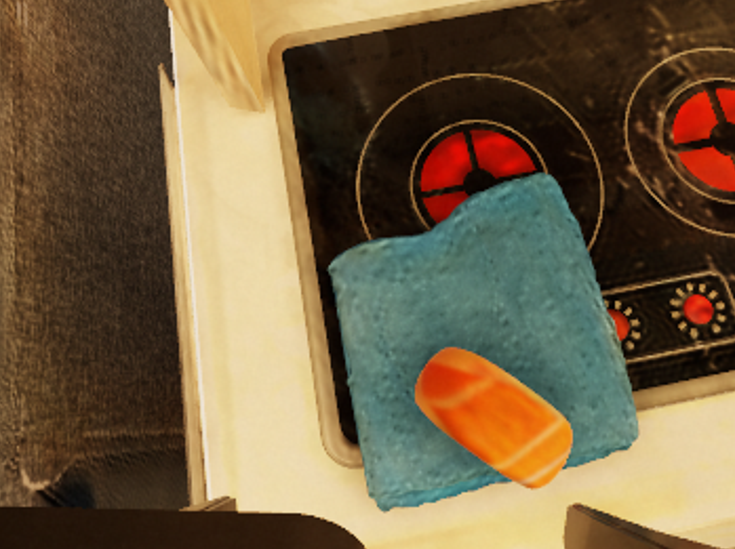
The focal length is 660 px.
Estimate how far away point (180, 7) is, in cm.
22.7
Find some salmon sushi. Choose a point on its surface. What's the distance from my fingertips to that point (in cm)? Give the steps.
Where the fingertips would meet: at (401, 516), depth ≈ 15.0 cm
Salmon sushi: at (460, 407), depth ≈ 22.7 cm
Forward = object depth − fingertip depth = 22.7 − 15.0 = 7.7 cm
Right of the fingertips ≈ 2.1 cm
Down from the fingertips ≈ 0.1 cm
Distance = √(forward² + right² + down²) = √(7.7² + 2.1² + 0.1²) = 8.0 cm
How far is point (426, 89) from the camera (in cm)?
30.4
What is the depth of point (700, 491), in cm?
25.4
